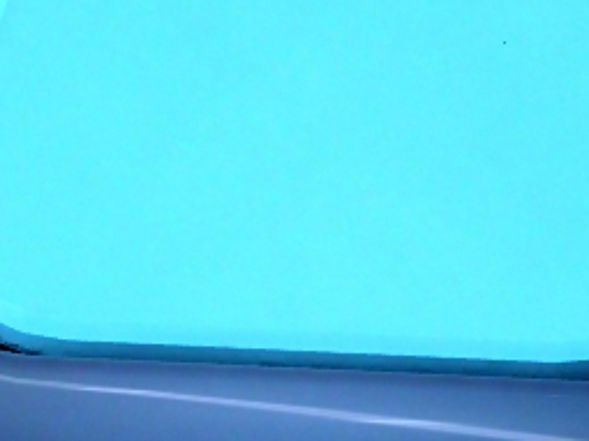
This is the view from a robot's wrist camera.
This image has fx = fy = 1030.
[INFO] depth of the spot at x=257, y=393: 7.5cm
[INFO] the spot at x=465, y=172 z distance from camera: 8.6cm
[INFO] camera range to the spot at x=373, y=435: 7.3cm
